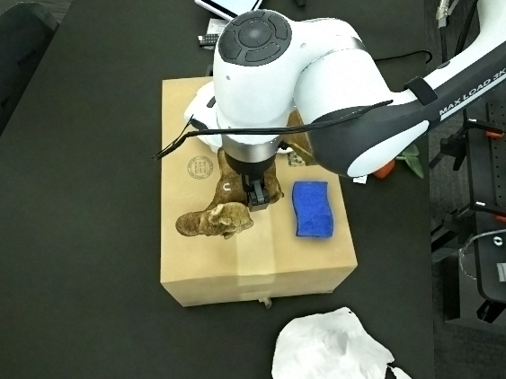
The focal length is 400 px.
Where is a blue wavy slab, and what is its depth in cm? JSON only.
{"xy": [315, 209], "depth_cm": 75.0}
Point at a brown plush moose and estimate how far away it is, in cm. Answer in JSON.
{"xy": [221, 212], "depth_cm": 64.4}
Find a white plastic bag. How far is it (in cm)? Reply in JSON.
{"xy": [333, 367], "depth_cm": 83.4}
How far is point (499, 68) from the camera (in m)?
0.362
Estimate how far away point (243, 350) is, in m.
0.899
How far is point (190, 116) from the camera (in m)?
0.509
